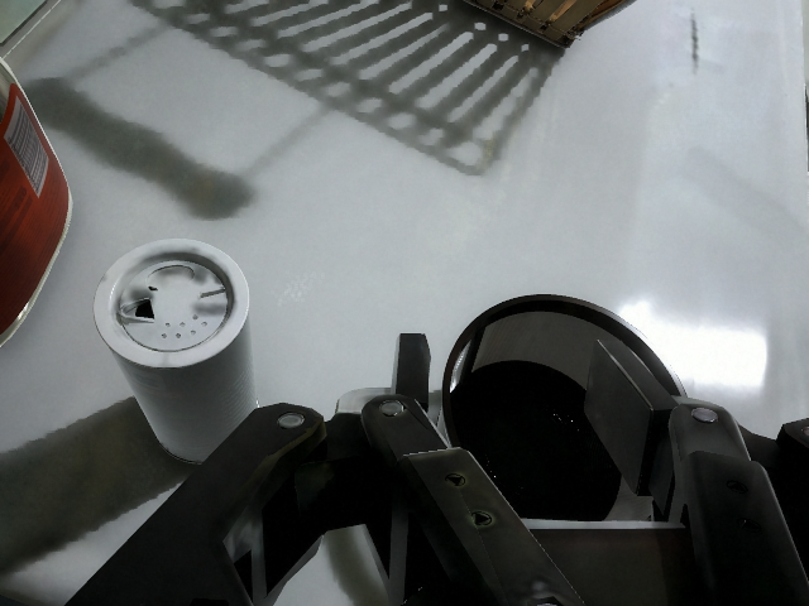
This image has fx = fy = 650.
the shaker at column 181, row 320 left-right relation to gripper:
left
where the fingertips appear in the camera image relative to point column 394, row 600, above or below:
above
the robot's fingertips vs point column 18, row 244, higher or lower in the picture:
lower
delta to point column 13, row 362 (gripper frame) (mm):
left 174; down 34; forward 73
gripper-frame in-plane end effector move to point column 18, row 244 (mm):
left 162; up 14
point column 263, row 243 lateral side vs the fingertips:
left
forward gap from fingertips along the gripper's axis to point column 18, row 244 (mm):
72
